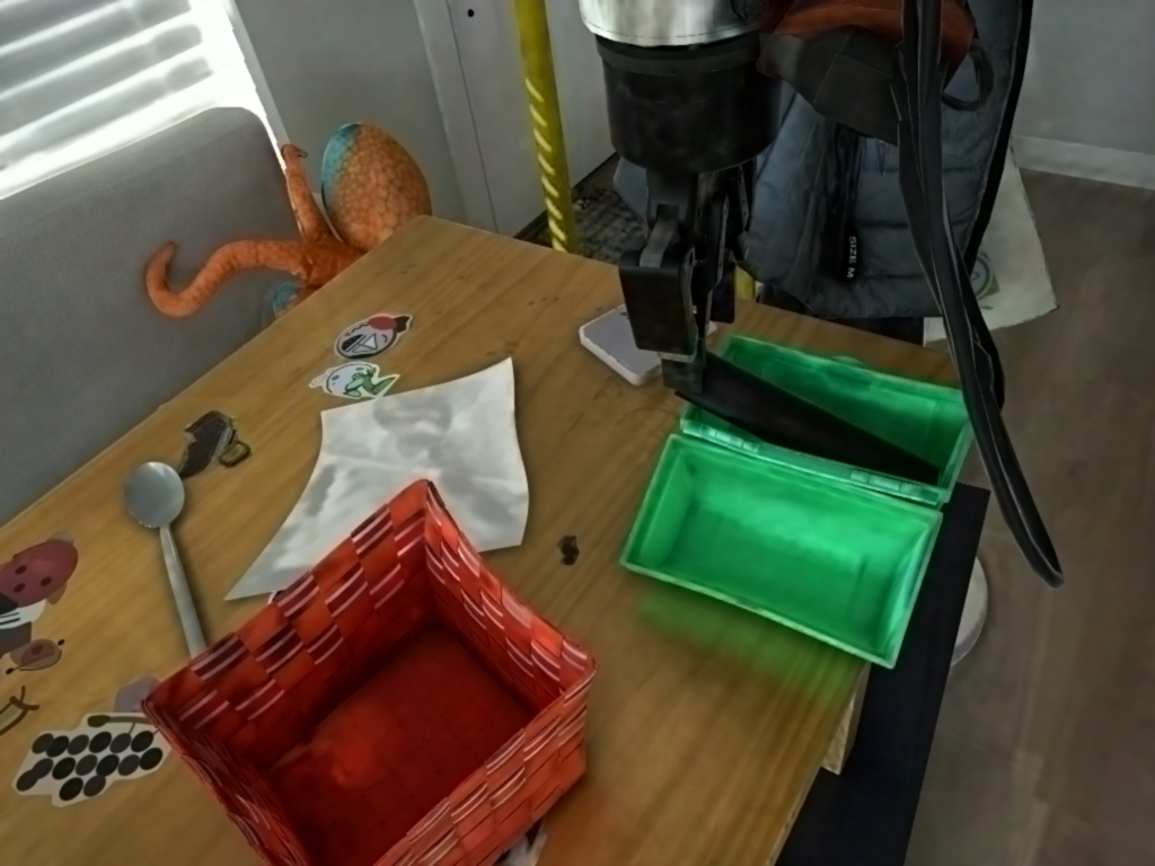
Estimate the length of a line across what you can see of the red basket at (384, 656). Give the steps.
Physical size ≈ 14.8 cm
Edges: (289, 586), (503, 853)
Apparent size = √((503 − 289)² + (853 − 586)²) = 342 px
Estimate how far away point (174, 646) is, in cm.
46.5
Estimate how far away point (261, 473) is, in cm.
55.6
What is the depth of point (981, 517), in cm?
110.9
